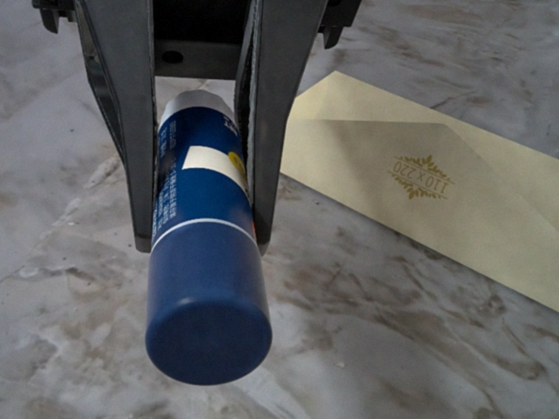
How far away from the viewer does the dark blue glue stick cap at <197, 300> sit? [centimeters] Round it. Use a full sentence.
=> From where the picture was taken, the dark blue glue stick cap at <197, 300> is about 12 centimetres away.
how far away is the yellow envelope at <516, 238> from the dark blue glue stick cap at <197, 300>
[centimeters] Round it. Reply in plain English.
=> Straight-line distance, the dark blue glue stick cap at <197, 300> to the yellow envelope at <516, 238>: 22 centimetres.
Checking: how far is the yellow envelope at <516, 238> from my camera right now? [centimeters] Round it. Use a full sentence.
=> The estimated depth of the yellow envelope at <516, 238> from the camera is 31 centimetres.
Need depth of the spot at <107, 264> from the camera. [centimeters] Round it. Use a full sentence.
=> The distance from the camera to the spot at <107, 264> is 31 centimetres.
